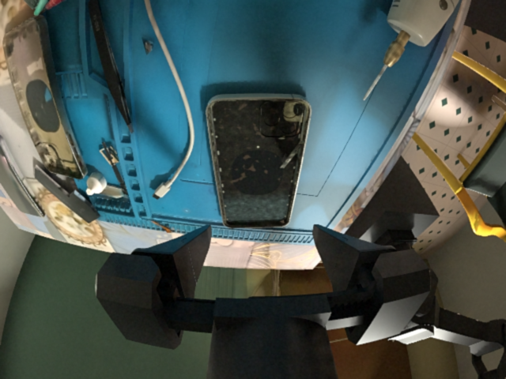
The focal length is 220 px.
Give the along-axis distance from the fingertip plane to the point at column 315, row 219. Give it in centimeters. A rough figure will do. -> 6 cm.
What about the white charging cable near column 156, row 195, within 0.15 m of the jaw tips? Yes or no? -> yes
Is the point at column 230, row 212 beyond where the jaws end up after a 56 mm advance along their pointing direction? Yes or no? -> no
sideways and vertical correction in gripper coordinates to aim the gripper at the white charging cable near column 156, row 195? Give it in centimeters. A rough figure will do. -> Shift 10 cm to the left and 2 cm up.
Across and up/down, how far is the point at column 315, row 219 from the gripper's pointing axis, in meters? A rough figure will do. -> In gripper coordinates, pointing the fingers straight at the point at column 315, row 219 calls for a shift of 0.06 m to the right and 0.03 m down.
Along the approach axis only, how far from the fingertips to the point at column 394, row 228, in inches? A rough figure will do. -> 3 in in the pointing direction.
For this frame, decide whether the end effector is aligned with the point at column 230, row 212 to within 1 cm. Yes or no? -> no
